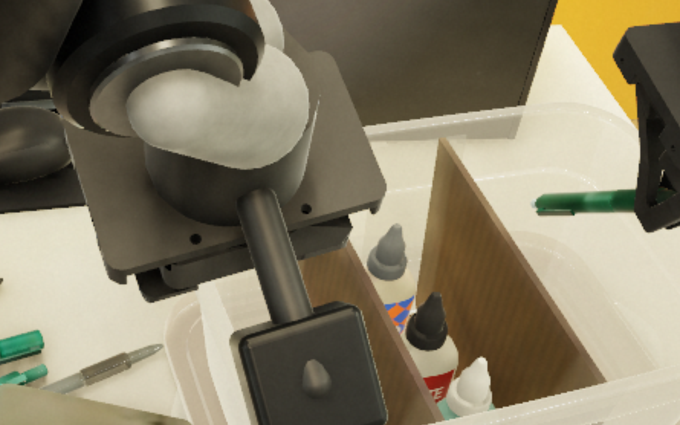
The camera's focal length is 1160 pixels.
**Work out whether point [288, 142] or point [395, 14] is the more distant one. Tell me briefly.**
Point [395, 14] is more distant.

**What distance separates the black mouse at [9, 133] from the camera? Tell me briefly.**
Somewhere near 28.7 in.

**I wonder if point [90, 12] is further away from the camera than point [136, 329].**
No.

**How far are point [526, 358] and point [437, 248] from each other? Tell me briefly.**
Looks like 4.0 in.

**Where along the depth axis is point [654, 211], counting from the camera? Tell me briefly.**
That's 20.7 in.

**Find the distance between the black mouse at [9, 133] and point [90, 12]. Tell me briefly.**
approx 18.5 in

